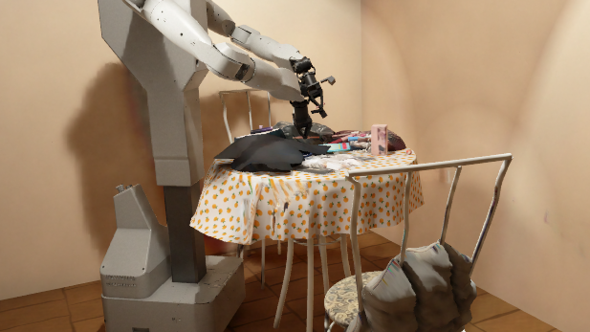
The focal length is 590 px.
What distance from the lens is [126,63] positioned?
2.361m

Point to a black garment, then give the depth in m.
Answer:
(261, 148), 2.220 m

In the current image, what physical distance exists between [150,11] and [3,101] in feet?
4.029

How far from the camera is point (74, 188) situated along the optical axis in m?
3.081

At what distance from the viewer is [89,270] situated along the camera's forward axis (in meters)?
3.195

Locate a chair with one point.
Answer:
[338,310]

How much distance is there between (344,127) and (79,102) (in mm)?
1570

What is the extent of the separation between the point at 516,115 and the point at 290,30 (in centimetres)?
142.1

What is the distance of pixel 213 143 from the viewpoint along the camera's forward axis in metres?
3.363

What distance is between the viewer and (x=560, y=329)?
2518 mm

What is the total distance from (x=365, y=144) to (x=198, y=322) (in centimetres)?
99.0

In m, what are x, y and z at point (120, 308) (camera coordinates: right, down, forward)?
(-0.722, 0.591, 2.451)

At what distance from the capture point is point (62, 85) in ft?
9.720

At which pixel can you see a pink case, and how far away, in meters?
(376, 148), 2.335 meters

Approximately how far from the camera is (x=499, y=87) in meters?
2.659

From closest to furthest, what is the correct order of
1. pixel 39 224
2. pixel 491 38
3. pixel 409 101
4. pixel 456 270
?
pixel 456 270 → pixel 491 38 → pixel 39 224 → pixel 409 101

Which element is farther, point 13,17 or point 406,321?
point 13,17

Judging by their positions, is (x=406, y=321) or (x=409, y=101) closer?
(x=406, y=321)

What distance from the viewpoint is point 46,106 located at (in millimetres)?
2949

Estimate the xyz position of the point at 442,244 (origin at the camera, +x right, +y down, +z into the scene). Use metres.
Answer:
(0.391, 0.208, 1.570)
